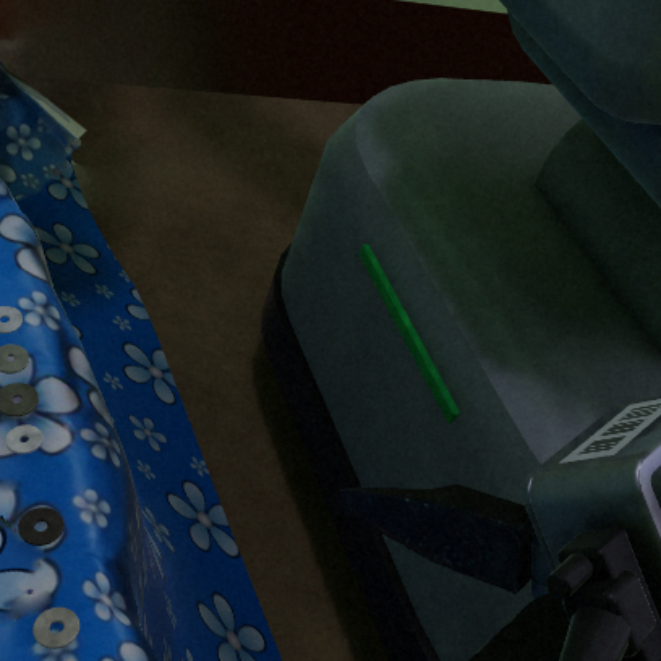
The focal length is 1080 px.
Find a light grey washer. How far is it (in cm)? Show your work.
Position in the image: (73, 629)
Edge pixels: (32, 628), (78, 628)
Apparent span = 78 - 32 = 46 px
Physical span ≈ 1.8 cm
Distance = focal length · physical span / apparent span = 1080 · 1.8 / 46 = 42.3 cm
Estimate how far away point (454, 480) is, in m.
0.622
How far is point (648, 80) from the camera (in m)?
0.457
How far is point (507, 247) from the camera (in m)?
0.679
